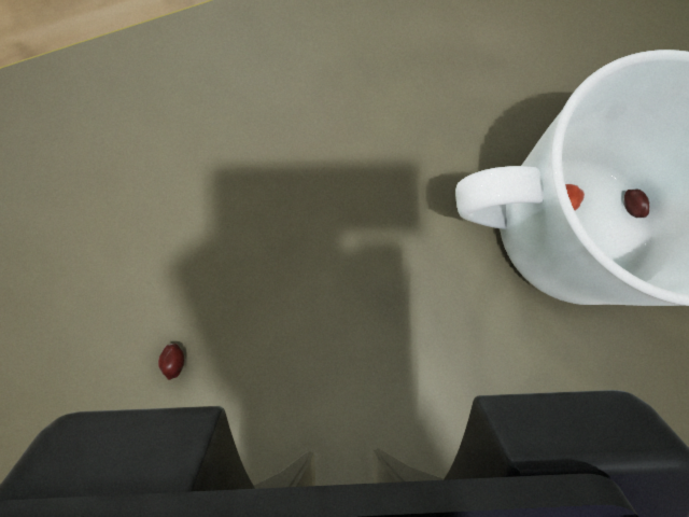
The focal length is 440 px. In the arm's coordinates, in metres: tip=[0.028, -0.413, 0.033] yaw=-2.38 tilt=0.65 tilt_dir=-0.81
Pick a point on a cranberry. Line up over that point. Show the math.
Cranberry: pixel (171, 359)
Spot straight below the gripper: (341, 433)
Error right in the image: about -0.074 m
Error up in the image: about 0.036 m
Image right, in the arm's axes = (cos(yaw), sin(yaw)) = (cos(-2.38), sin(-2.38)) = (-0.724, -0.690)
Image up, in the arm's axes = (-sin(yaw), cos(yaw)) = (0.690, -0.724)
Move = error right * image right + error up * image up = -0.074 * (-0.724, -0.690) + 0.036 * (0.690, -0.724) = (0.078, 0.025) m
Target = tip + move = (0.028, -0.413) + (0.078, 0.025) = (0.106, -0.388) m
Distance to move = sqrt(0.078^2 + 0.025^2) = 0.082 m
Lined up to begin with (within 0.02 m)? 0.082 >= 0.02, so no
